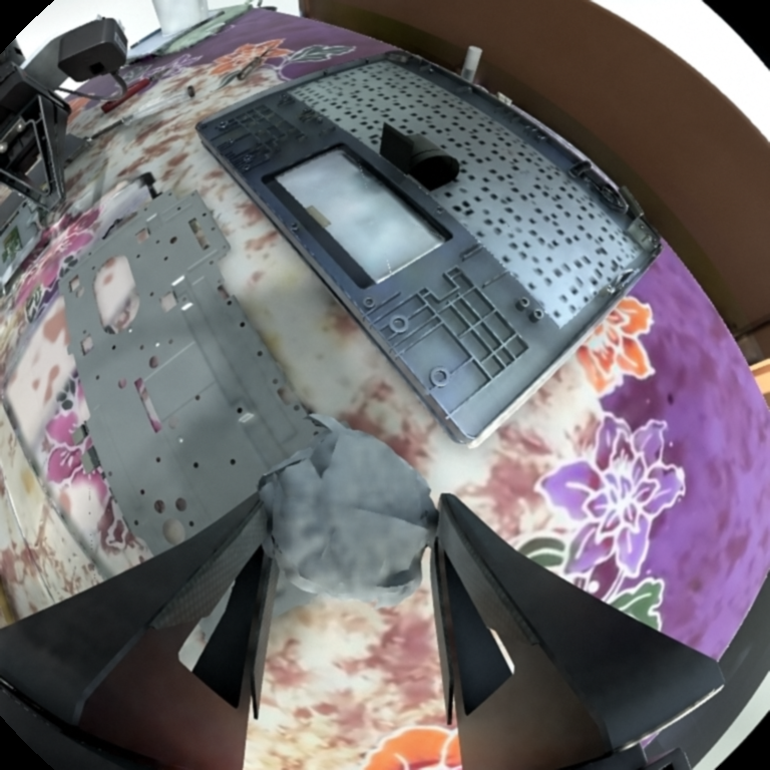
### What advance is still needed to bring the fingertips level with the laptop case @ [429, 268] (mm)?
102mm.

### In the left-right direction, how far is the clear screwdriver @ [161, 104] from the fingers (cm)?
Left by 21.0cm.

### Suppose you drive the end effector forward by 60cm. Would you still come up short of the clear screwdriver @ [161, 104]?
Nope.

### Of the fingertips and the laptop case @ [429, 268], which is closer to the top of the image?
The laptop case @ [429, 268].

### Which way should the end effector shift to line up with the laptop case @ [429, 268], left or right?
Right.

